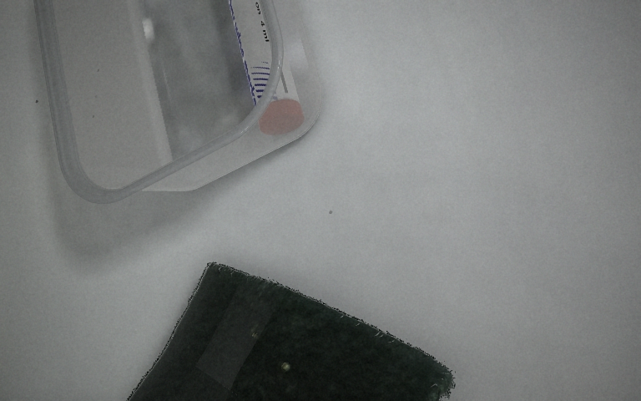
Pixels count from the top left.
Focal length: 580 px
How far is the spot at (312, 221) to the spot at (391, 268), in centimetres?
3.8 cm
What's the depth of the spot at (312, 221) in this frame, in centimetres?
23.2 cm
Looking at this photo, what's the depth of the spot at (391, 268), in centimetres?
21.4 cm
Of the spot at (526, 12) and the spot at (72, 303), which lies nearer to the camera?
The spot at (526, 12)
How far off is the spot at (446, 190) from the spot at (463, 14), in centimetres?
6.7 cm
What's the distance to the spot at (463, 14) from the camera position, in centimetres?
21.5 cm
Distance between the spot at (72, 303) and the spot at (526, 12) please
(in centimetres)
24.6 cm
